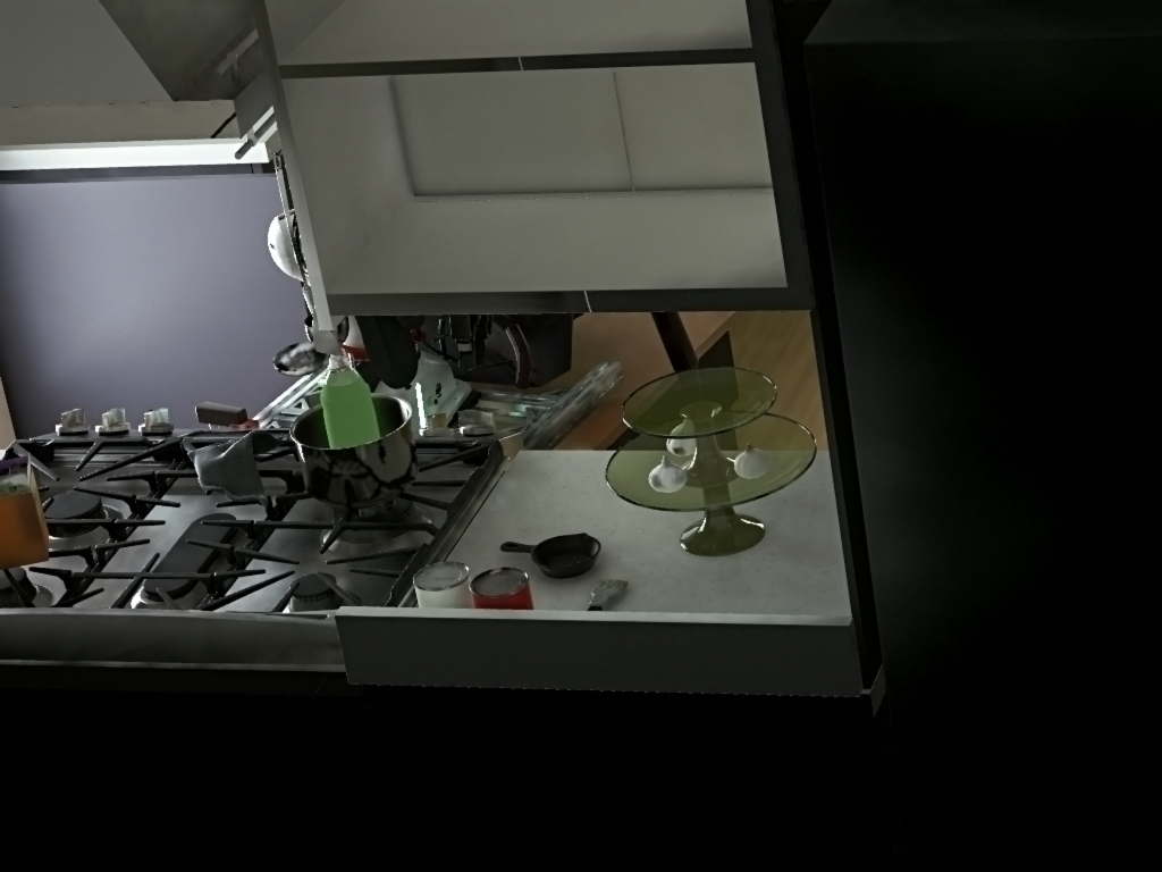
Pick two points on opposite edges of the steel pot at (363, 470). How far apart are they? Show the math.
Real span: about 16.0 cm
Opposite edges: (300, 464), (414, 441)
Span in the image = sqrt((414 - 300)^2 + (464 - 441)^2) = 116 px
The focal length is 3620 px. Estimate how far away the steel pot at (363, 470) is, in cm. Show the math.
Distance = focal length * real span / span in the image = 3620 * 16.0 / 116 = 499.3 cm
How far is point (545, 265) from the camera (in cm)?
438.0
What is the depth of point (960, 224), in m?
4.134
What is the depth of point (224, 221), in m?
6.527
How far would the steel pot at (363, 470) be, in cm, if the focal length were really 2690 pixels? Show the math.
Distance = focal length * real span / span in the image = 2690 * 16.0 / 116 = 371.0 cm
